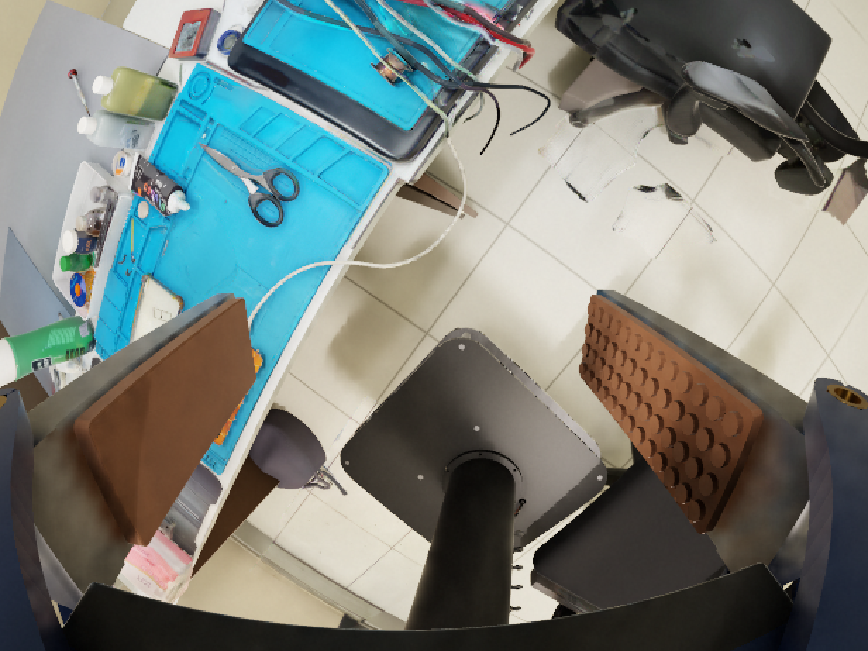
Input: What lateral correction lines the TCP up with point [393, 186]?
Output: left by 0.017 m
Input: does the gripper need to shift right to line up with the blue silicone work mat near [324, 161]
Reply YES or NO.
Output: NO
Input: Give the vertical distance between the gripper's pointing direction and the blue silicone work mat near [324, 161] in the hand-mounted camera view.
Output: up by 0.064 m
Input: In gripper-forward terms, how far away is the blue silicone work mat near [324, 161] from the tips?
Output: about 0.334 m
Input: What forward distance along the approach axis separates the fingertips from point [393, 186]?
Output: about 0.316 m
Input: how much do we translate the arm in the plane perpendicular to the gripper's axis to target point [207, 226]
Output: left by 0.242 m, then up by 0.004 m
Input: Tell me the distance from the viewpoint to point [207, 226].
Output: about 0.432 m
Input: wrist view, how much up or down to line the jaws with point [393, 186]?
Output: up by 0.034 m
